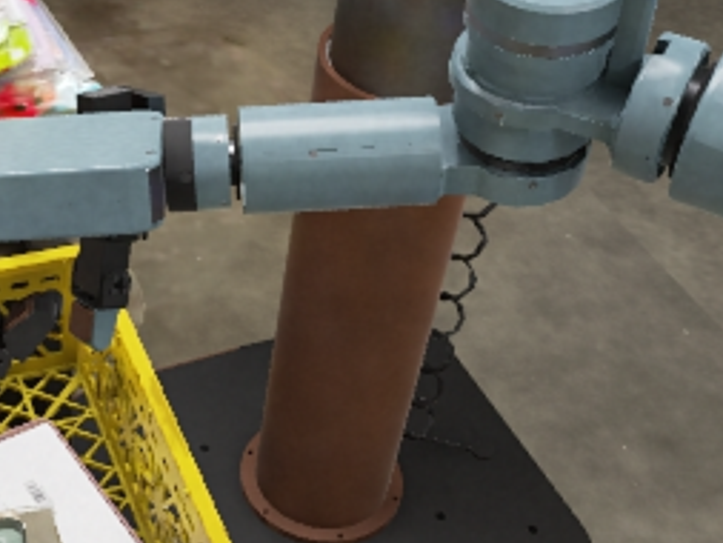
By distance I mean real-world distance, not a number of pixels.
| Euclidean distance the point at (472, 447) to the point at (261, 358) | 0.29 metres |
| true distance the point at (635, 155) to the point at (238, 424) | 1.09 metres |
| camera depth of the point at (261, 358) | 1.66 metres |
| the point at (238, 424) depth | 1.57 metres |
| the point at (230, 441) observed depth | 1.55 metres |
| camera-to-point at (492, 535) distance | 1.51 metres |
